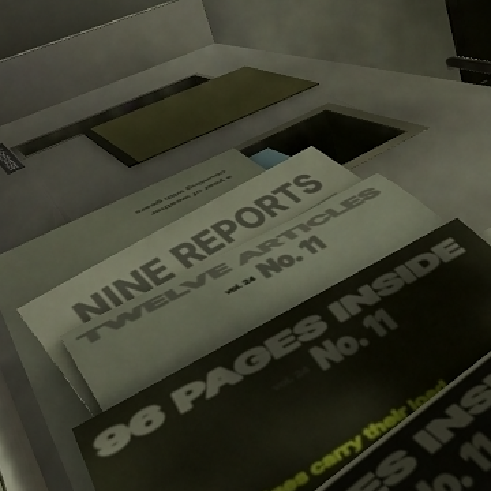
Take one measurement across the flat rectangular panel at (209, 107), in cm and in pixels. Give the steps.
Real size ~ 28.9 cm
Opposite edges: (105, 150), (287, 76)
Size in pixels = sqrt((287 - 105)**2 + (150 - 76)**2) = 196 px
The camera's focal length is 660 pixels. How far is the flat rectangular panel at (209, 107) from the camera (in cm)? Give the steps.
Distance from the camera = focal length * real size / size in pixels = 660 * 28.9 / 196 = 97.3 cm
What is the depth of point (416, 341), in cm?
28.3
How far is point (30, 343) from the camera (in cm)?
38.2
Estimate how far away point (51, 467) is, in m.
0.392
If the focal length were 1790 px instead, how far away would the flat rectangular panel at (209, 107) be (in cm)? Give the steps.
Distance from the camera = focal length * real size / size in pixels = 1790 * 28.9 / 196 = 263.9 cm
